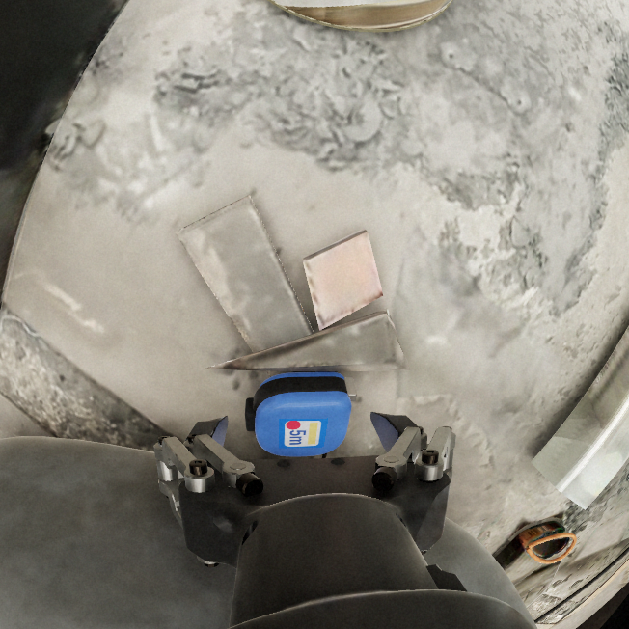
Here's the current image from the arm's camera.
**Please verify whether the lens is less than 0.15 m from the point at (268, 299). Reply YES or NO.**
NO

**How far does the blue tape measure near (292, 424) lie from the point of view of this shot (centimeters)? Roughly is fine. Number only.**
23

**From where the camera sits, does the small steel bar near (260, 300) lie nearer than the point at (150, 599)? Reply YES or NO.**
NO

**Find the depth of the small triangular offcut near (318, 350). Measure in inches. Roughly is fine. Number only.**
9

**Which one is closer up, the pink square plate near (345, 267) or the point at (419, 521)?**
point at (419, 521)

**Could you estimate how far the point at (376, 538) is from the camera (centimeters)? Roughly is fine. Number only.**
7

